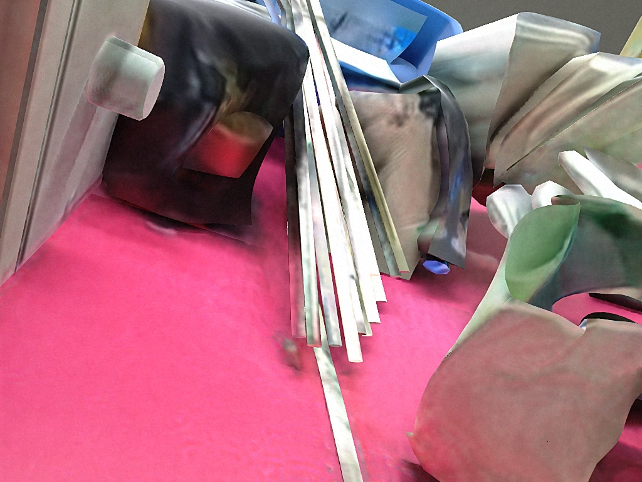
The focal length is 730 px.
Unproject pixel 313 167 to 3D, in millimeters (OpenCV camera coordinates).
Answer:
(-4, -36, 361)

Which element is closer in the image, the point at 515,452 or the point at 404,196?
the point at 515,452

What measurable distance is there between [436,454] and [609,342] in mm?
69

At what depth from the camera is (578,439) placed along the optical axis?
0.264 metres

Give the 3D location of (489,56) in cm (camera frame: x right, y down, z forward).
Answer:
(9.2, -10.1, 40.1)

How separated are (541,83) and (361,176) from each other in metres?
0.112

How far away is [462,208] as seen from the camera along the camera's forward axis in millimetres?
385

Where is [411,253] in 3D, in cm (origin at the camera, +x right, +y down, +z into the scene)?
(4.7, 0.7, 37.8)

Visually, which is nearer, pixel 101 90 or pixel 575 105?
pixel 101 90

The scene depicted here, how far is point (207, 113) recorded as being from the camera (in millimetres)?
316

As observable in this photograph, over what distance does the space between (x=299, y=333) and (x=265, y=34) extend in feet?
0.502

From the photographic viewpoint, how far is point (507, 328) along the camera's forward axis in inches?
8.73

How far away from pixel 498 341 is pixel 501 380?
0.022 metres

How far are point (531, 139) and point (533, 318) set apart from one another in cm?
18.5

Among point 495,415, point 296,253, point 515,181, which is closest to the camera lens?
point 495,415

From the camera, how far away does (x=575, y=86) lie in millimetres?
377

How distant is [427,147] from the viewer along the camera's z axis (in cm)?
38.0

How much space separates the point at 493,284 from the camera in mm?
231

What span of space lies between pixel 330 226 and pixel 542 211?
0.100m

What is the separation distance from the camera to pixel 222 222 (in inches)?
13.69

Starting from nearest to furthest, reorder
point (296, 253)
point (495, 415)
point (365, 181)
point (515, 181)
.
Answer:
point (495, 415), point (296, 253), point (365, 181), point (515, 181)

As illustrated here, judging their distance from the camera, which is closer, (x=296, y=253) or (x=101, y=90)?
(x=101, y=90)

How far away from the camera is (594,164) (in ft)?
1.208
